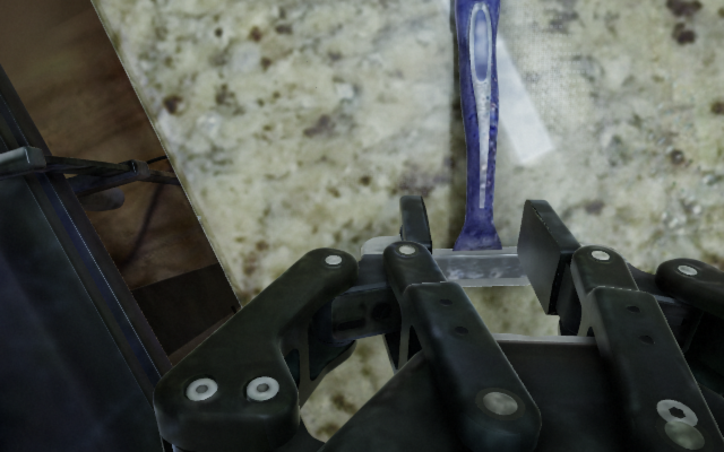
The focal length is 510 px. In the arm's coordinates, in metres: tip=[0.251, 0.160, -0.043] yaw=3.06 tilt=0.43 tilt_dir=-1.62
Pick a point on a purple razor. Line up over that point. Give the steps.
Purple razor: at (477, 40)
Where the gripper would land: (456, 219)
Gap right in the picture ≈ 0.004 m
Gap up in the picture ≈ 0.066 m
Picture right, in the arm's axes = (cos(yaw), sin(yaw)) = (cos(3.06), sin(3.06)) = (-0.997, 0.082)
Picture up, in the arm's axes = (-sin(yaw), cos(yaw)) = (-0.082, -0.997)
Move = gap right × picture right + gap up × picture up = 0.004 × (-0.997, 0.082) + 0.066 × (-0.082, -0.997) = (-0.009, -0.065) m
Target = tip + move = (0.251, 0.160) + (-0.009, -0.065) = (0.242, 0.095) m
Length of the move = √((-0.009)² + (-0.065)²) = 0.066 m
Lined up before moving (within 0.02 m)? 0.066 ≥ 0.02, so no
